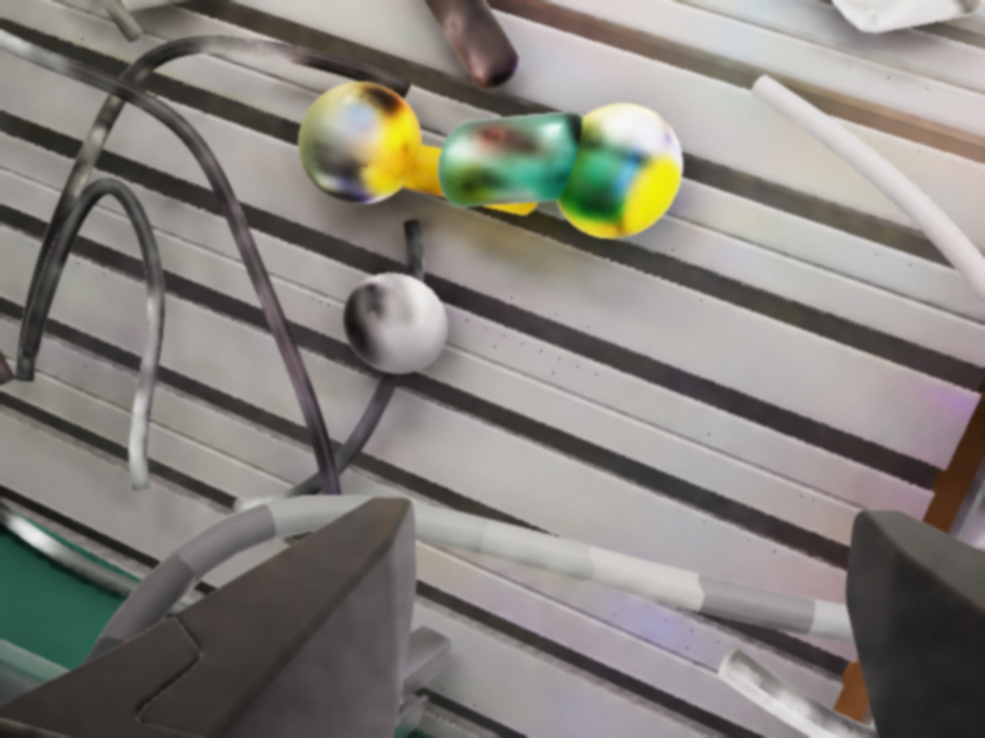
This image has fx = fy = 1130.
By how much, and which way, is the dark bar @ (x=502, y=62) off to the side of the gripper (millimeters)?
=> 25 mm left
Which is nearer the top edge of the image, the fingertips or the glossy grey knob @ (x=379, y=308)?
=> the glossy grey knob @ (x=379, y=308)
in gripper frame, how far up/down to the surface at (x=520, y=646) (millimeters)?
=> 142 mm down
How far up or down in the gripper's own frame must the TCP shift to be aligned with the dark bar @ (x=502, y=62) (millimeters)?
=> 29 mm up
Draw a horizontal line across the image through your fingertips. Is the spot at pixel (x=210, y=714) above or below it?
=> below
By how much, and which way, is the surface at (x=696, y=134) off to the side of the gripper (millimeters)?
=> 32 mm right
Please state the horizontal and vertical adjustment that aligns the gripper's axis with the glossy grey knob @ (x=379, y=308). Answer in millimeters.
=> 58 mm left, 36 mm down
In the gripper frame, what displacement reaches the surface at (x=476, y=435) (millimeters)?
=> 31 mm left, 80 mm down, 215 mm forward
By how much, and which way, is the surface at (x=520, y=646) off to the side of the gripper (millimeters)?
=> 17 mm left
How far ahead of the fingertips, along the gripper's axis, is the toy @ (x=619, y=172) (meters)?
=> 0.203 m
